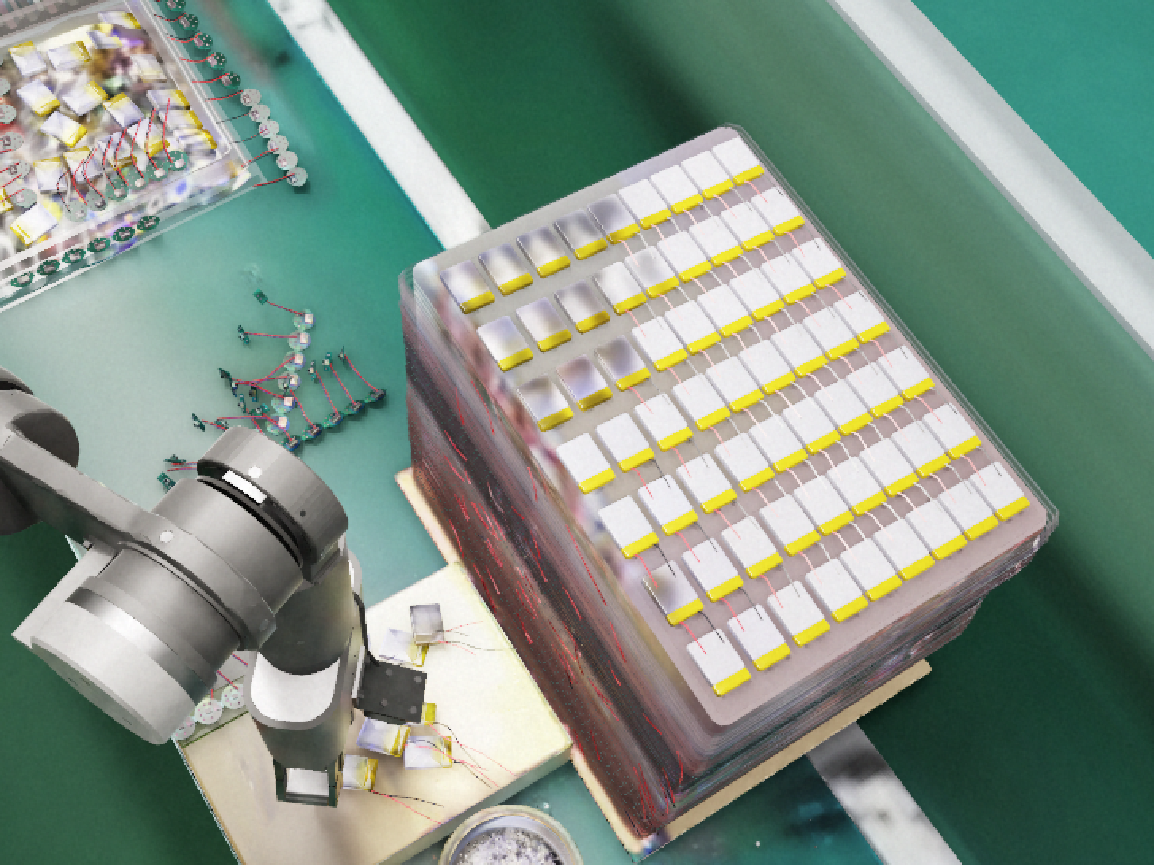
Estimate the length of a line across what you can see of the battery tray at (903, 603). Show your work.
Physical size ≈ 30.5 cm
Opposite edges: (591, 182), (882, 637)
Size in the image = √((882 - 591)² + (637 - 182)²) = 540 px
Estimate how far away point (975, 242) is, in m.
1.11
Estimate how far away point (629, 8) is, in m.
1.19
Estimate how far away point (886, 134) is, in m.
1.16
